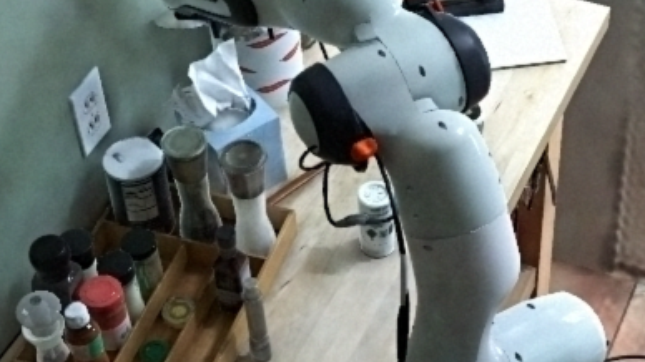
[request] Between point (585, 201) and point (210, 329), which is further from where the shot was taken?
[reply] point (585, 201)
[request] Between point (188, 288) and point (339, 67), which is further from where the shot was taken?
[reply] point (188, 288)
[request] Between point (152, 150) and point (582, 246), which is further from where the shot was taken?
[reply] point (582, 246)
[request] Are the camera and point (443, 186) separated by more than 0.8 m?
[reply] yes
